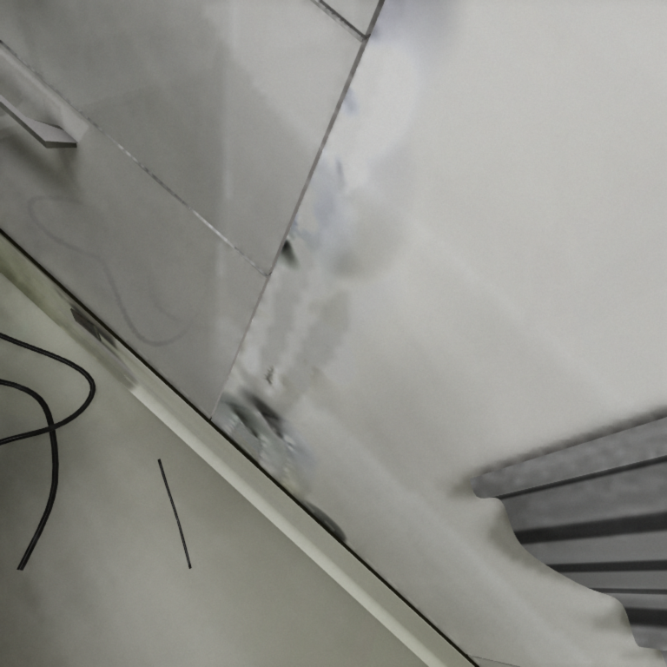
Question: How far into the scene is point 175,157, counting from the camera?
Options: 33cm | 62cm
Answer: 33cm

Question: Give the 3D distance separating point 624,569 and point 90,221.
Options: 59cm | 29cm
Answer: 59cm

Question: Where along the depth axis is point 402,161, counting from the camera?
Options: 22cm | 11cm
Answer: 22cm

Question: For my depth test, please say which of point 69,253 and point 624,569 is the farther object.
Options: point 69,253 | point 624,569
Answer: point 69,253

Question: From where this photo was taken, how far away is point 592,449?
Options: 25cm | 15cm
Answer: 25cm

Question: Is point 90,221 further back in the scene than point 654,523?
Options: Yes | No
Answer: Yes

